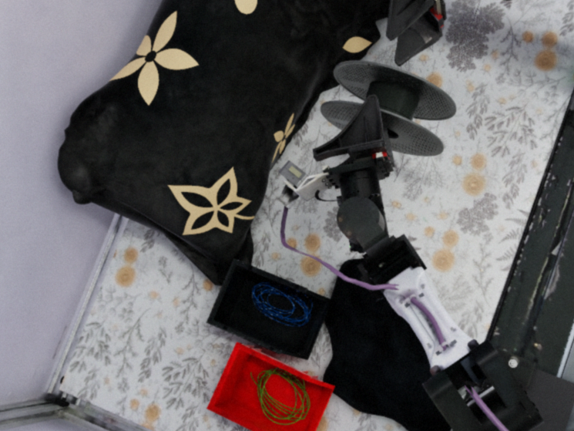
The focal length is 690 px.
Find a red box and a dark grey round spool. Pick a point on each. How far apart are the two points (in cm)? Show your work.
Red box: at (233, 402), depth ≈ 122.0 cm
Dark grey round spool: at (400, 111), depth ≈ 103.4 cm
Difference in the image plane ≈ 56.5 cm
Depth difference = 122.0 - 103.4 = 18.6 cm
Straight-line distance = √(difference in the image plane² + depth difference²) = √(56.5² + 18.6²) = 59.5 cm
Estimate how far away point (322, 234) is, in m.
1.254
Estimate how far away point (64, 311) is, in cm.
127.2
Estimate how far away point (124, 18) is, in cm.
115.1
